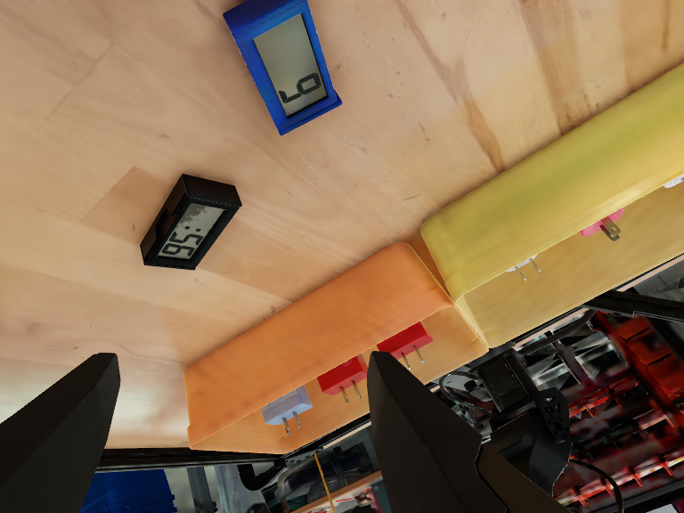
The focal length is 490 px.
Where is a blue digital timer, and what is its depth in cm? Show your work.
Location: (282, 49)
Edge pixels: (250, 74), (319, 41)
Apparent size = sqrt((319 - 250)**2 + (74 - 41)**2) = 76 px
True size ~ 3.2 cm
Distance = focal length * true size / apparent size = 490 * 3.2 / 76 = 20.6 cm
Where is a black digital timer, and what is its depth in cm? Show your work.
Location: (186, 245)
Edge pixels: (161, 208), (215, 240)
Apparent size = sqrt((215 - 161)**2 + (240 - 208)**2) = 63 px
True size ~ 3.6 cm
Distance = focal length * true size / apparent size = 490 * 3.6 / 63 = 28.0 cm
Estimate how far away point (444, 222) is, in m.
0.363
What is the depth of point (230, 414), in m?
0.400
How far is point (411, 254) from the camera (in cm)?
38.1
